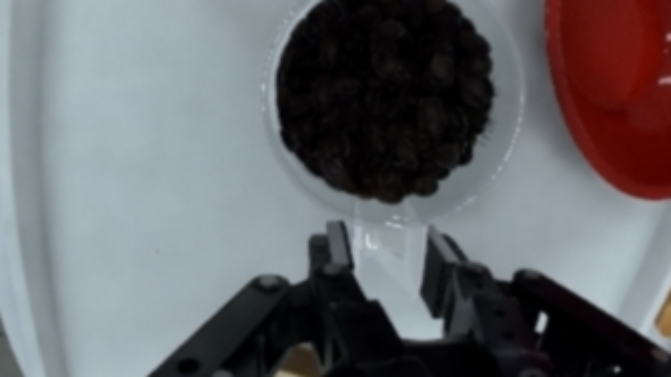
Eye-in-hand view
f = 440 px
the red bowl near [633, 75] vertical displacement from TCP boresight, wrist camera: up: 3.1 inches
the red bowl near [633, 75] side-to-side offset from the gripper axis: right: 6.7 inches
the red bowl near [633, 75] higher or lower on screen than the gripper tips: higher
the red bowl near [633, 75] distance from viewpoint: 7.7 inches
